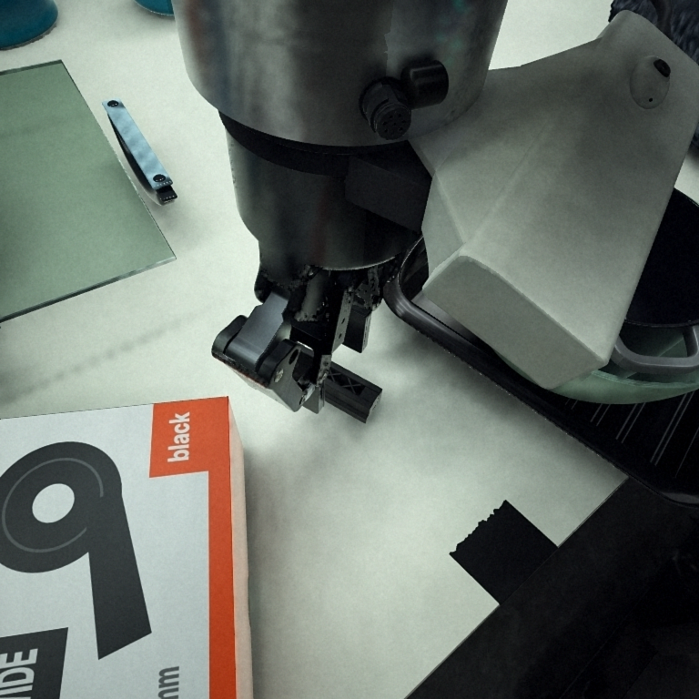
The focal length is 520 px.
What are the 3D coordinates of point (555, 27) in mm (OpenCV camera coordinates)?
(236, -369, 593)

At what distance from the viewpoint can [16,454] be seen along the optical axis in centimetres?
22.5

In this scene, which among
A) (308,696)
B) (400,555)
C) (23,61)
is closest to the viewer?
(308,696)

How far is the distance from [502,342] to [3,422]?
0.22m

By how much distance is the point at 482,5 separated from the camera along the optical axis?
0.377ft

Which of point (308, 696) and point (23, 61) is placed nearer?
point (308, 696)

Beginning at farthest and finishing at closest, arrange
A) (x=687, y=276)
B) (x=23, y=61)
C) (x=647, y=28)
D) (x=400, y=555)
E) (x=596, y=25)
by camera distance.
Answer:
(x=596, y=25) → (x=23, y=61) → (x=687, y=276) → (x=400, y=555) → (x=647, y=28)

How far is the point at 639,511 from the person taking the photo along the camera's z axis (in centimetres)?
107.5

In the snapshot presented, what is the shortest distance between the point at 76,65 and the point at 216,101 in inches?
18.65

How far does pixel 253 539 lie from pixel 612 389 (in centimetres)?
19.7

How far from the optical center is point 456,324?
0.35 meters

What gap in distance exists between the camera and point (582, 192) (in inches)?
4.88

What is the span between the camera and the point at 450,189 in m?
0.12

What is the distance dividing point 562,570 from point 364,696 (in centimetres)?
90.6

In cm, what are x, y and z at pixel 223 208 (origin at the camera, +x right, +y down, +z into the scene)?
(-9.8, -11.0, 40.4)

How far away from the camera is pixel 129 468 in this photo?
0.23 meters

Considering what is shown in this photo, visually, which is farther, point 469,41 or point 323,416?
point 323,416

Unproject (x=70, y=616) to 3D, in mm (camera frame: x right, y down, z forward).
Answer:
(-104, 100, 193)

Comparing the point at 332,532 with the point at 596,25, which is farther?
the point at 596,25

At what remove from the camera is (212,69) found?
4.94 inches

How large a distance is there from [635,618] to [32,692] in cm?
101.1

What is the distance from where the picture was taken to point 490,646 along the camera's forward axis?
0.93 metres

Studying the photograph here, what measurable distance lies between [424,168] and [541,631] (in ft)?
3.40
